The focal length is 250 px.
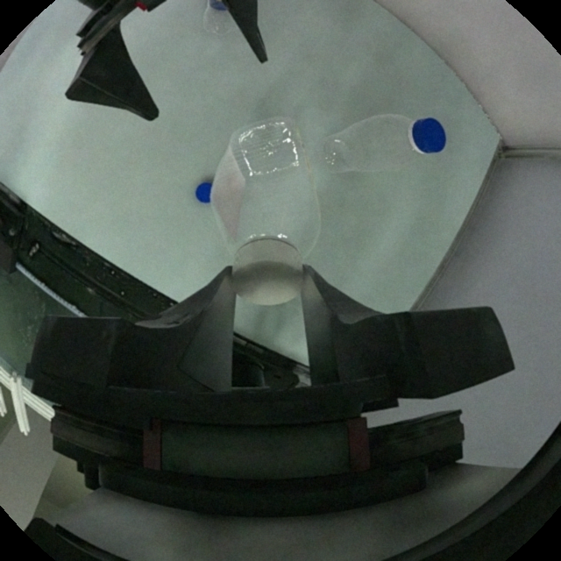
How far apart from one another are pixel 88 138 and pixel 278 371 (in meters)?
0.520

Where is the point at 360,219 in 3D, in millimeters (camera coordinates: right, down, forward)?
(131, -100, 382)

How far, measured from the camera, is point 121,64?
111mm

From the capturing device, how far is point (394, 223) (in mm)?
393

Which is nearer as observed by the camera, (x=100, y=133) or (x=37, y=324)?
(x=100, y=133)

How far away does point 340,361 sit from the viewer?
7.2 cm

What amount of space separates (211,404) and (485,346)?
0.041 m

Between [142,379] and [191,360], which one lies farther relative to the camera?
[191,360]

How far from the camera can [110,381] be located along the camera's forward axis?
0.030 m

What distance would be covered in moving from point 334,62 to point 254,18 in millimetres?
311

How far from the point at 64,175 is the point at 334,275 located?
50.1cm

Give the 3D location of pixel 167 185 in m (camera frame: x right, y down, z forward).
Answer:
(-0.166, -0.140, 0.321)

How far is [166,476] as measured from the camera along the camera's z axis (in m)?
0.026

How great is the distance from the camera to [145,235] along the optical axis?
0.339 meters

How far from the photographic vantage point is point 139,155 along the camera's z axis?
298mm

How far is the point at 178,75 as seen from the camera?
26.5 cm
